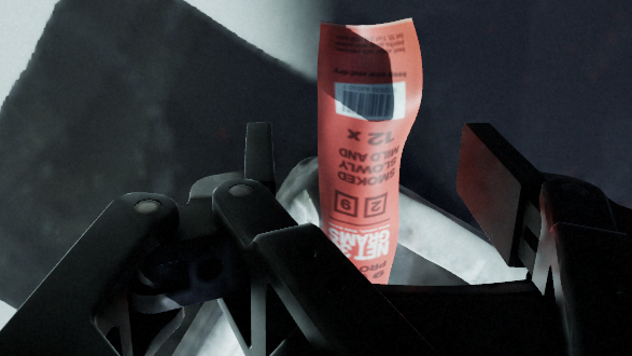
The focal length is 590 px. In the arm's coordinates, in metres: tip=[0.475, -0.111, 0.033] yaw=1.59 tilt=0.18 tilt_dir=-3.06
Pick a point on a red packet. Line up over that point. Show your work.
Red packet: at (364, 67)
Where the gripper would land: (352, 137)
Offset right in the image: about 0.002 m
Offset up in the image: about 0.023 m
Image right, in the arm's axes = (cos(yaw), sin(yaw)) = (cos(1.59), sin(1.59)) = (-0.019, 1.000)
Image up, in the arm's axes = (-sin(yaw), cos(yaw)) = (-1.000, -0.019)
Move = offset right * image right + offset up * image up = 0.002 * (-0.019, 1.000) + 0.023 * (-1.000, -0.019) = (-0.023, 0.002) m
Target = tip + move = (0.475, -0.111) + (-0.023, 0.002) = (0.452, -0.109) m
Distance to move = sqrt((-0.023)^2 + 0.002^2) = 0.023 m
Lined up before moving (within 0.02 m)? 0.023 >= 0.02, so no
